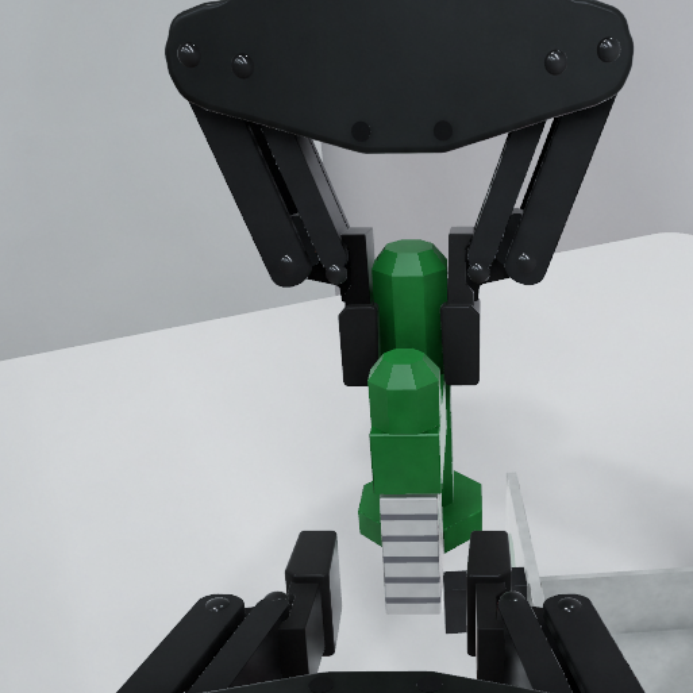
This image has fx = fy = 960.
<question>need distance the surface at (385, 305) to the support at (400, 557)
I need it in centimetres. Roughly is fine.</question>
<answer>About 5cm.</answer>
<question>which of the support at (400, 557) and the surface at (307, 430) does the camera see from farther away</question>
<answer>The surface at (307, 430), by depth.</answer>
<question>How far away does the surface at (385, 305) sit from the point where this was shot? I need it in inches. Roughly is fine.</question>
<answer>It's about 8in away.</answer>
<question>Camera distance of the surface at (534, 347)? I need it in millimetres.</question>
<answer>Around 661mm.</answer>
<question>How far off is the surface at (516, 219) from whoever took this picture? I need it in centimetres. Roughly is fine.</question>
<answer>Its depth is about 20cm.</answer>
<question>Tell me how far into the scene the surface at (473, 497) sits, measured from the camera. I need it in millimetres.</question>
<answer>Approximately 231mm.</answer>
